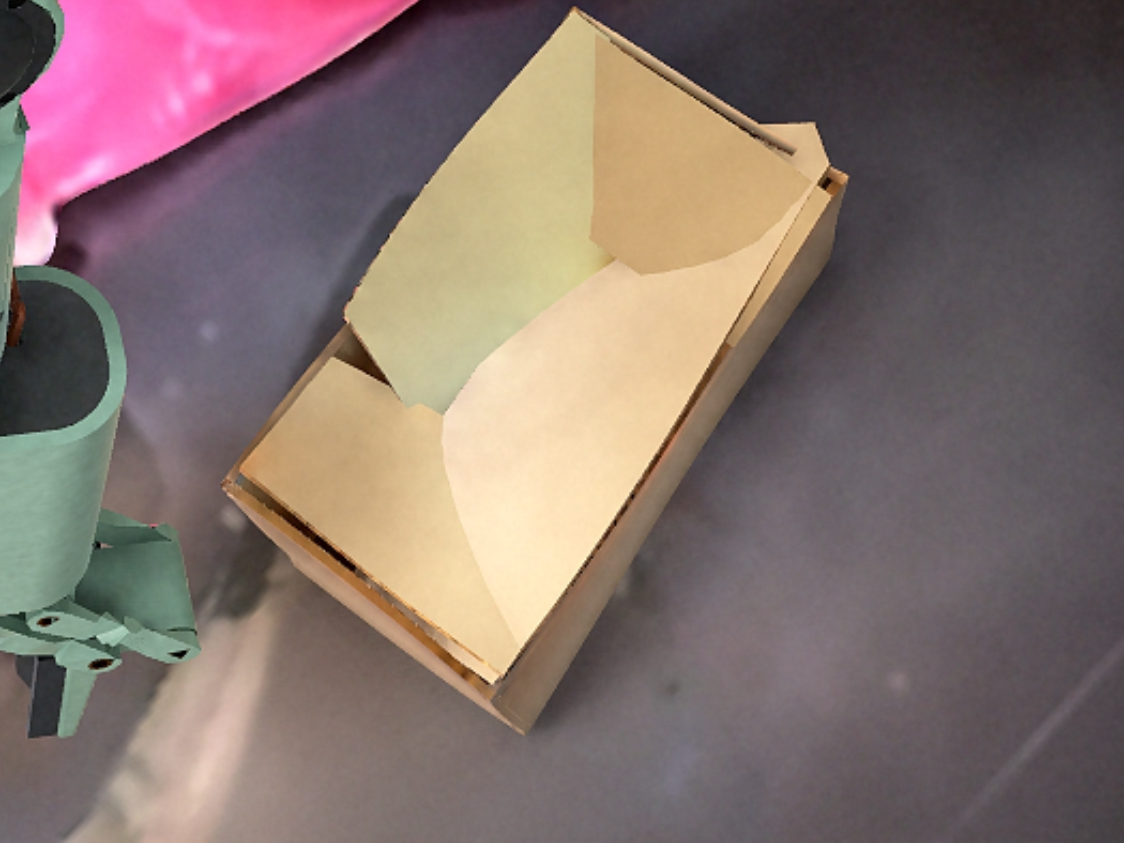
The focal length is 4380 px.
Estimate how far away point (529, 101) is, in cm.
119.9
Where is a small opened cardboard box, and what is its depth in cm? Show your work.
Position in the image: (467, 525)
Endpoints: (366, 620), (714, 98)
Apparent size = sqrt((714 - 366)^2 + (620 - 98)^2) = 627 px
True size: about 17.3 cm
Distance from the camera = focal length * true size / apparent size = 4380 * 17.3 / 627 = 120.9 cm
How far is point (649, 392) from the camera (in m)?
1.178
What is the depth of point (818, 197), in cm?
119.0
